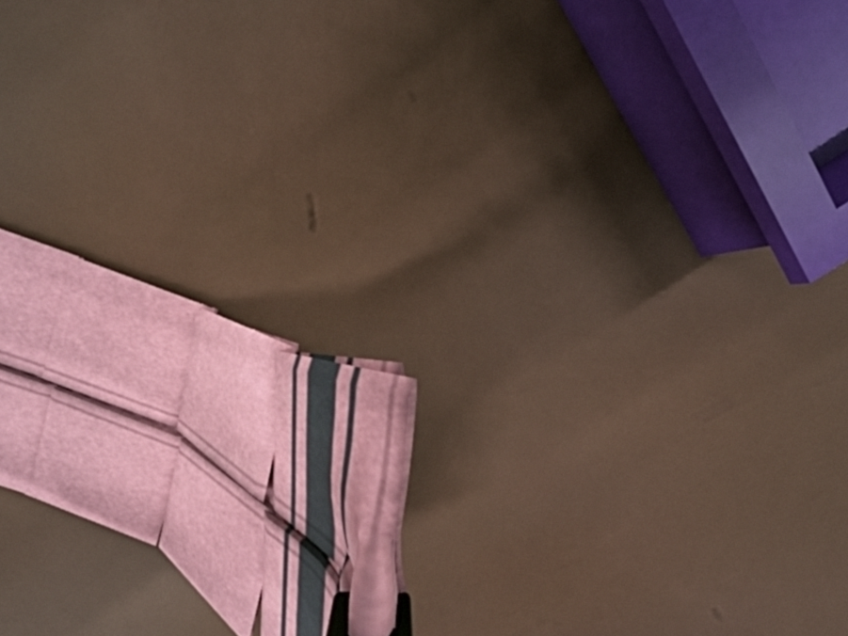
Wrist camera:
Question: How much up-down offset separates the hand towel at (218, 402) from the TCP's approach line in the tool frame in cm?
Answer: up: 4.9

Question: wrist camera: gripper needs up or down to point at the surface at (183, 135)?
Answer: up

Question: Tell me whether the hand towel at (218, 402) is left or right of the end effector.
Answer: left

